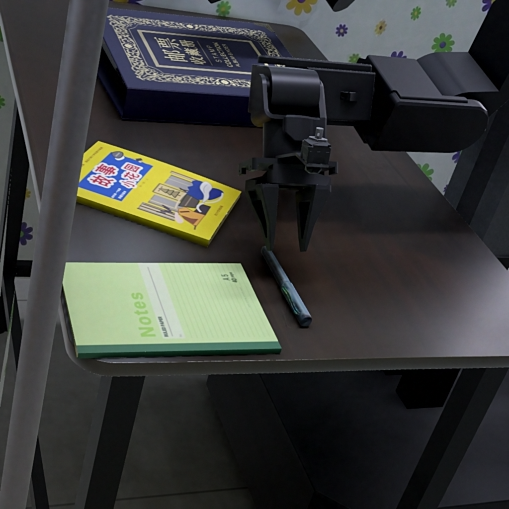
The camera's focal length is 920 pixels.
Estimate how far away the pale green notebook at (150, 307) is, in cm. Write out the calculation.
Physical size: about 21.2 cm
Opposite edges: (67, 310), (260, 305)
Size in pixels = sqrt((260 - 67)^2 + (310 - 305)^2) = 193 px
Distance from the camera = focal length * physical size / size in pixels = 920 * 21.2 / 193 = 101.1 cm
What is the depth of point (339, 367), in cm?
99.1
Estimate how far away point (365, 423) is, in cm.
167.1
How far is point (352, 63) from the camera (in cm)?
113.8
